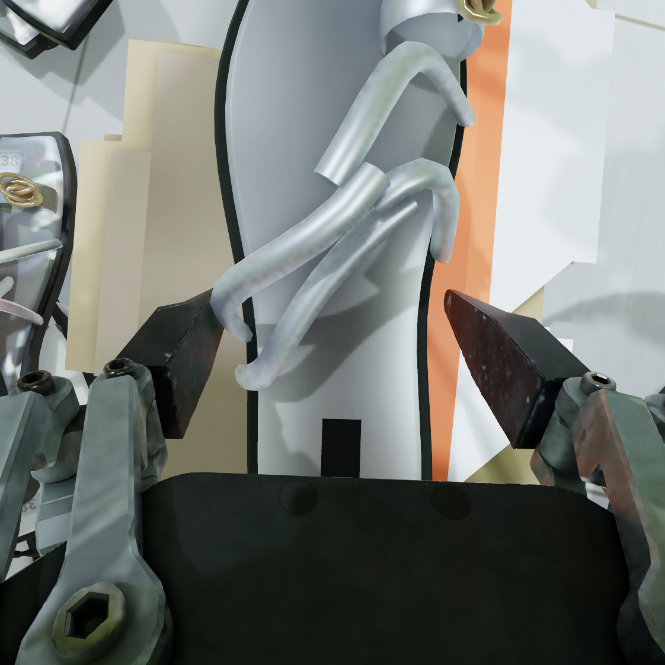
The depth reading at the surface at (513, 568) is 4.4cm.
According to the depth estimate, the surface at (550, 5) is 23.5cm from the camera.
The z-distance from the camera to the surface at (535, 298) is 24.9cm.
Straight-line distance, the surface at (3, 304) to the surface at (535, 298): 31.1cm.
